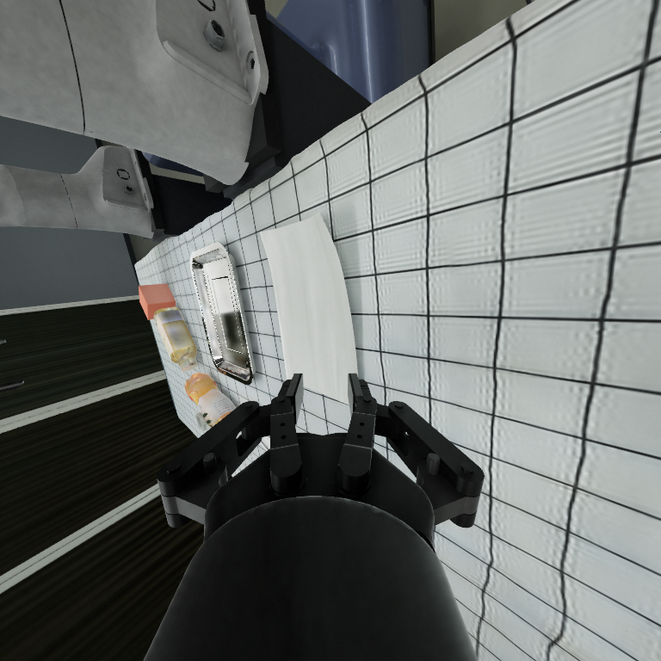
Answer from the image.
### closest to cam between the surface at (388, 434) and the orange drink bottle @ (201, 382)?
the surface at (388, 434)

### What depth would a depth sensor at the camera report for the metallic tray @ (218, 262), in inches?
16.9 inches

### Let me know the depth of the white sheet @ (325, 355). Answer in inches.
11.4 inches

### how far between the yellow drink bottle @ (181, 347) and the orange drink bottle @ (201, 382)
Answer in inches.
4.8 inches

### Which one is more in the foreground, the surface at (372, 418) or the yellow drink bottle @ (181, 347)?
the surface at (372, 418)

### depth of the surface at (41, 345)
Answer in inches.
42.5 inches

### How much distance separates the camera from the surface at (367, 92), in inches?
19.8 inches

